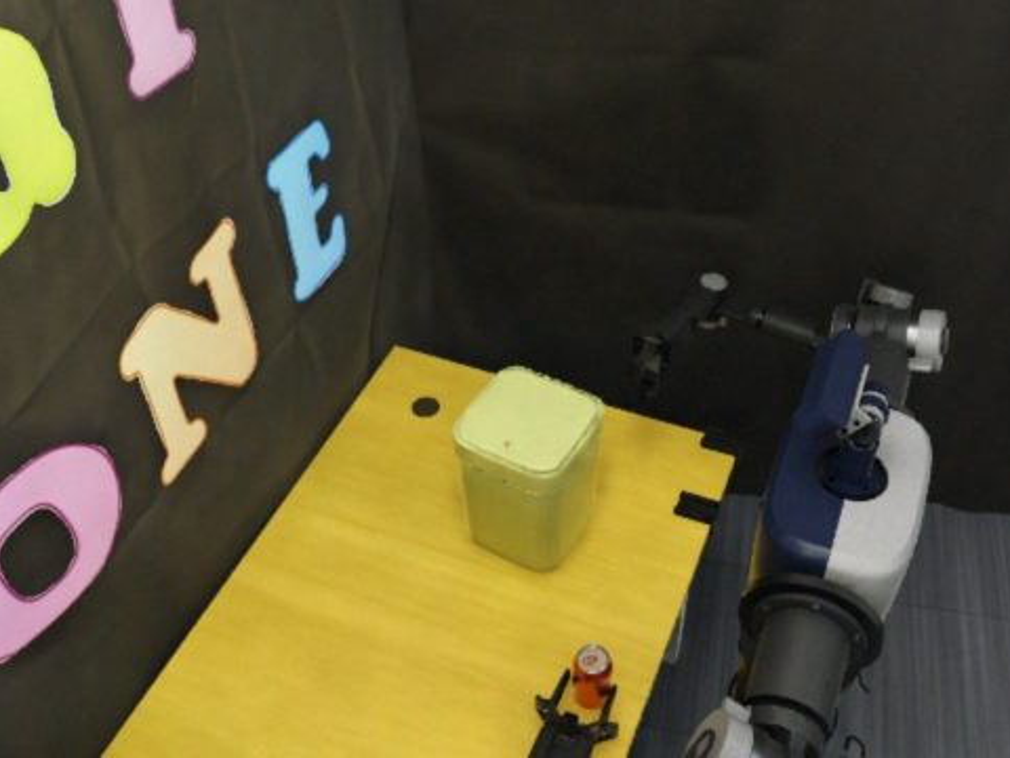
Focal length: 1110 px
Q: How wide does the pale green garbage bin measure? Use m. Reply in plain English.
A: Somewhere near 0.26 m.
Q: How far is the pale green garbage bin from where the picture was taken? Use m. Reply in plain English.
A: The depth is 1.87 m.
